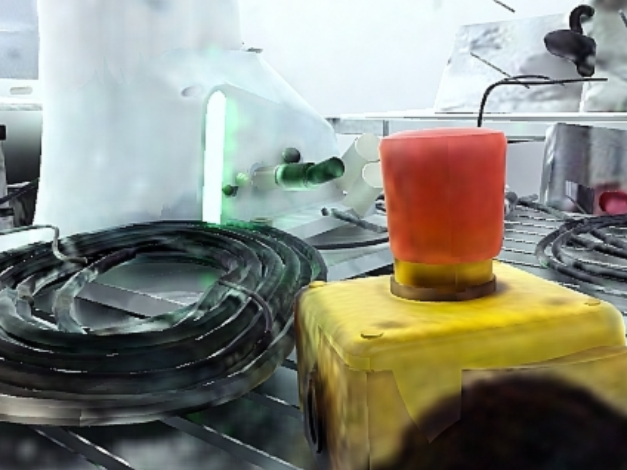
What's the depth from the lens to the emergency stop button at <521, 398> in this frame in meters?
around 0.176 m

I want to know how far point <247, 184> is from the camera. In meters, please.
around 0.395 m

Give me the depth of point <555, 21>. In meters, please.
around 0.813 m

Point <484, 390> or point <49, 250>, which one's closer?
point <484, 390>

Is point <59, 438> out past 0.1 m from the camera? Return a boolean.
true

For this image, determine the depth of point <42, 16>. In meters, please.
around 0.390 m

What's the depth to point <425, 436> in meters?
around 0.172 m

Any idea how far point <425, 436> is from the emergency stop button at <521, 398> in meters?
around 0.026 m

